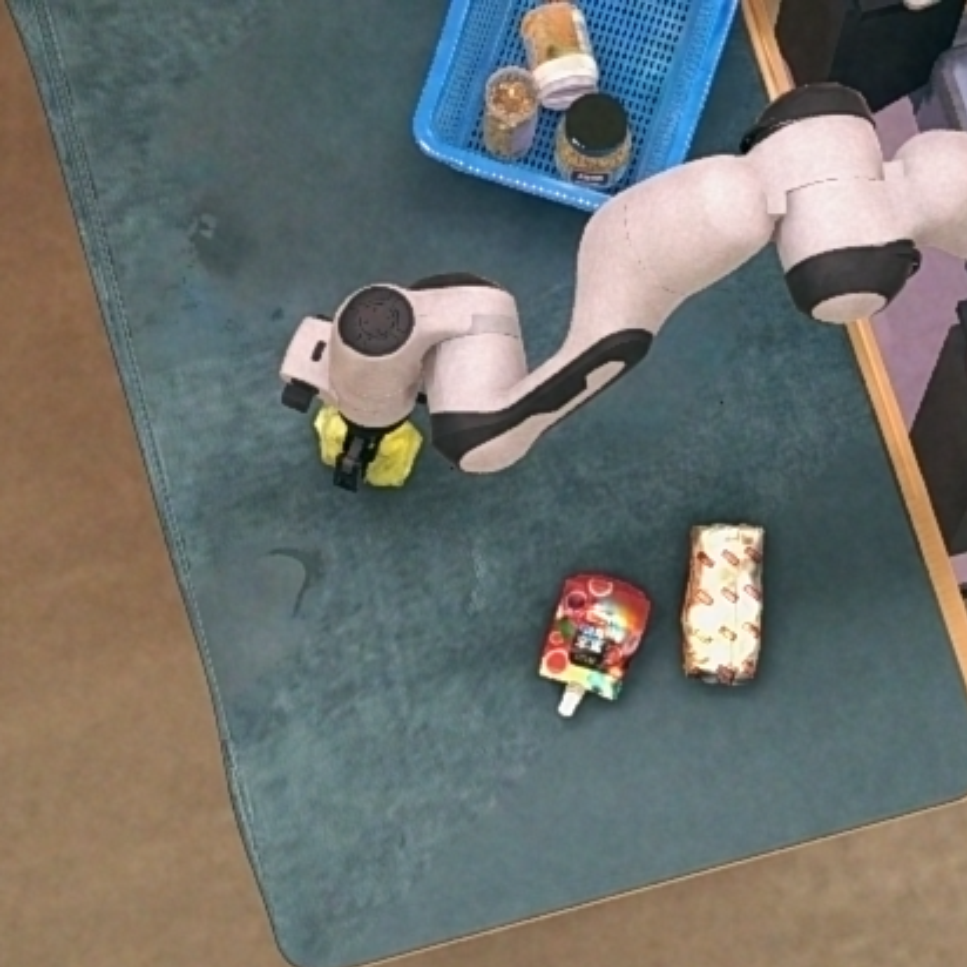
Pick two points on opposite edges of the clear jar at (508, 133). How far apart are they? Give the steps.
Physical size ≈ 5.0 cm
Edge pixels: (483, 131), (532, 136)
Size in pixels = √((532 − 483)² + (136 − 131)²) = 49 px
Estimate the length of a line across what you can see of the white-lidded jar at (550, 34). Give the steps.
Physical size ≈ 6.6 cm
Edge pixels: (523, 41), (586, 27)
Size in pixels = √((586 − 523)² + (41 − 27)²) = 65 px
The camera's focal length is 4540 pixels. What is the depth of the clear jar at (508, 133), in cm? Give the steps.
Depth = focal length × physical size ÷ size in pixels = 4540 × 5.0 ÷ 49 = 463.3 cm
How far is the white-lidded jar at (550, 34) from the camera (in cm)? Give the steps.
Depth = focal length × physical size ÷ size in pixels = 4540 × 6.6 ÷ 65 = 461.0 cm
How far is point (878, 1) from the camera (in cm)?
468.0
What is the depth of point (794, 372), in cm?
457.6
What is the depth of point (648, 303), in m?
4.073
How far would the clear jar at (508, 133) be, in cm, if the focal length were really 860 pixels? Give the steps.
Depth = focal length × physical size ÷ size in pixels = 860 × 5.0 ÷ 49 = 87.8 cm
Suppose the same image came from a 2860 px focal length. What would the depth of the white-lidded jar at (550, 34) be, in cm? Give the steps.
Depth = focal length × physical size ÷ size in pixels = 2860 × 6.6 ÷ 65 = 290.4 cm
